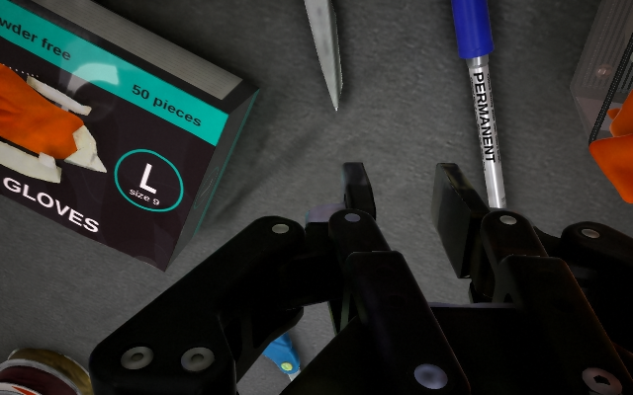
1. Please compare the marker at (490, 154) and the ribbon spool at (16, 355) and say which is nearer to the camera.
The marker.
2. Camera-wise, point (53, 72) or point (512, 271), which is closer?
Point (512, 271).
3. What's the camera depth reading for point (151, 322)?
~8.8 centimetres.
